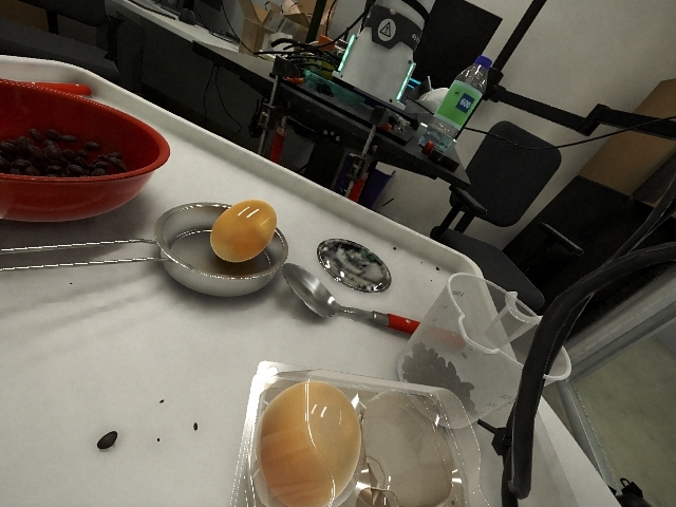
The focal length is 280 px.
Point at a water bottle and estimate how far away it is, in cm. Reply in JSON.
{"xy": [451, 107], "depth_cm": 55.7}
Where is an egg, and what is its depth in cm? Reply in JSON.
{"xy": [239, 242], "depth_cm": 21.8}
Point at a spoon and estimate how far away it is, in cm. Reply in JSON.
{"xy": [317, 299], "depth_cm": 24.3}
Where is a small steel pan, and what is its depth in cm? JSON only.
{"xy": [192, 229], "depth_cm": 25.0}
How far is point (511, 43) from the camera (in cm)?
69.6
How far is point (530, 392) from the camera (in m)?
0.088
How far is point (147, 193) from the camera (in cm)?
27.1
